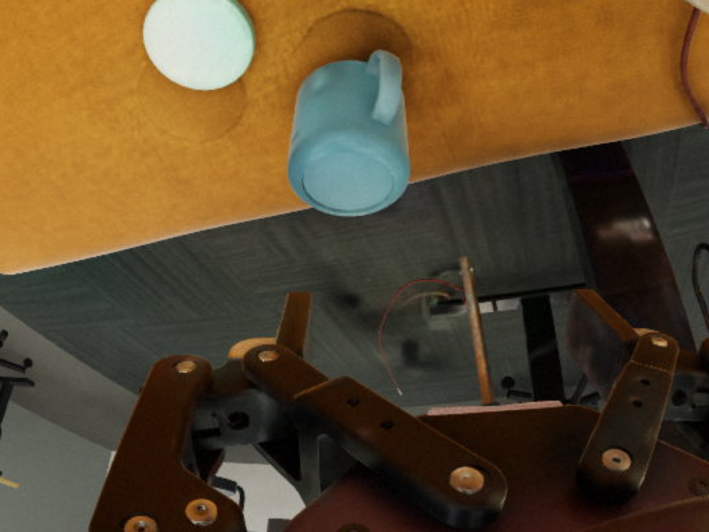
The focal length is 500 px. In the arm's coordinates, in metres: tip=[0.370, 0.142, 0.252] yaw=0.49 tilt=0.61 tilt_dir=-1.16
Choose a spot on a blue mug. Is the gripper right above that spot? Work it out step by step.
Blue mug: at (350, 113)
Where the gripper would land: (417, 8)
Error right in the picture ≈ -0.040 m
Error up in the picture ≈ -0.045 m
Picture right, in the arm's axes = (cos(yaw), sin(yaw)) = (cos(0.49), sin(0.49)) = (0.882, 0.471)
Picture up, in the arm's axes = (-sin(yaw), cos(yaw)) = (-0.471, 0.882)
Move = error right × picture right + error up × picture up = -0.040 × (0.882, 0.471) + (-0.045) × (-0.471, 0.882) = (-0.014, -0.059) m
Goal = tip + move = (0.370, 0.142) + (-0.014, -0.059) = (0.356, 0.083) m
Length of the move = √((-0.014)² + (-0.059)²) = 0.061 m
Lined up (within 0.02 m)? 0.061 ≥ 0.02, so no
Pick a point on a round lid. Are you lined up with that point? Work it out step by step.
Round lid: at (190, 40)
Where the gripper would land: (417, 8)
Error right in the picture ≈ -0.159 m
Error up in the picture ≈ -0.023 m
Picture right, in the arm's axes = (cos(yaw), sin(yaw)) = (cos(0.49), sin(0.49)) = (0.882, 0.471)
Picture up, in the arm's axes = (-sin(yaw), cos(yaw)) = (-0.471, 0.882)
Move = error right × picture right + error up × picture up = -0.159 × (0.882, 0.471) + (-0.023) × (-0.471, 0.882) = (-0.129, -0.095) m
Goal = tip + move = (0.370, 0.142) + (-0.129, -0.095) = (0.241, 0.047) m
Length of the move = √((-0.129)² + (-0.095)²) = 0.160 m
Lined up (within 0.02 m)? 0.160 ≥ 0.02, so no
